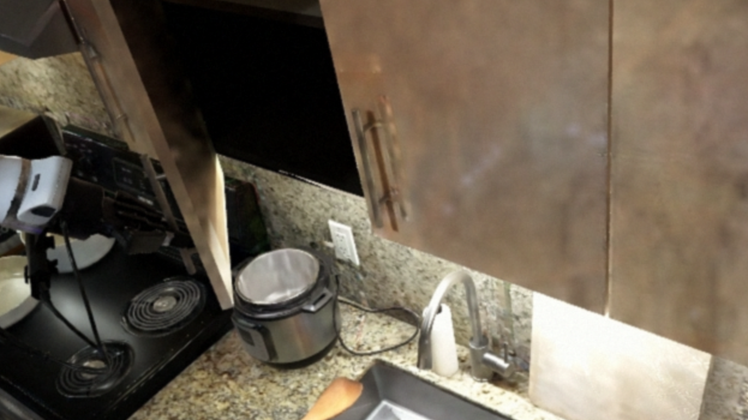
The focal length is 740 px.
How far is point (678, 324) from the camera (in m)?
0.905
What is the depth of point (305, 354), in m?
1.727
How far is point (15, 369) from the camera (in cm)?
181.1
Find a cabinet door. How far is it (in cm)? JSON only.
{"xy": [131, 13], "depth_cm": 92.1}
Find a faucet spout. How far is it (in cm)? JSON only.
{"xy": [440, 291], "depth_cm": 140.4}
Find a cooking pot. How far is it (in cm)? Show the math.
Position in the image: (285, 281)
Endpoints: (240, 295), (316, 258)
Size in pixels = sqrt((316 - 240)^2 + (295 - 258)^2) = 85 px
Real size ≈ 19.8 cm
Depth = focal length * real size / size in pixels = 740 * 19.8 / 85 = 172.4 cm
